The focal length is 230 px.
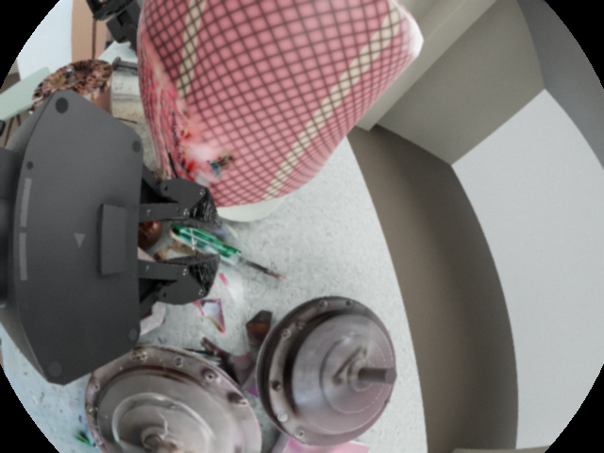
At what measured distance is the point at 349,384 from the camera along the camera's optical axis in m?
0.193

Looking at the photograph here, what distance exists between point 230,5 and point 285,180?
160 millimetres

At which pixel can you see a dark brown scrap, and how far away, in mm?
(260, 324), 273 mm

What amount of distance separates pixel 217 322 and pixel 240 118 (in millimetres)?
232

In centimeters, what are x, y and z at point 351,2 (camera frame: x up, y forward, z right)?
(11.6, 7.5, 2.6)

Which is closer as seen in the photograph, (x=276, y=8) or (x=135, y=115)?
(x=276, y=8)

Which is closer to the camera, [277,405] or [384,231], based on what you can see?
[277,405]

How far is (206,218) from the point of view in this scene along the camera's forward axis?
15.1 centimetres

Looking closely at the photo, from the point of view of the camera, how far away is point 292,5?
0.077 m

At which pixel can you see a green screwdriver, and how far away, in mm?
(227, 255), 279 mm

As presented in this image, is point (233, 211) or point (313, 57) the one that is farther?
point (233, 211)

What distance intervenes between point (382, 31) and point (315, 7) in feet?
0.142

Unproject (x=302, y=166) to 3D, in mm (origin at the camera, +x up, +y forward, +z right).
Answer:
(56, 211, 0)

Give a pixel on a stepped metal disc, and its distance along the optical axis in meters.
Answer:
(334, 347), 0.213 meters

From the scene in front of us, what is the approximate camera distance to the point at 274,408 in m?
0.178

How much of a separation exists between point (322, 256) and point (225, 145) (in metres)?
0.258

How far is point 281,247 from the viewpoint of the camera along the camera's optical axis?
13.71 inches

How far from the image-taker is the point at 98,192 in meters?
0.048

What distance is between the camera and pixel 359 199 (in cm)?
49.7

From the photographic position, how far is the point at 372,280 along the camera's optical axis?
0.407 m
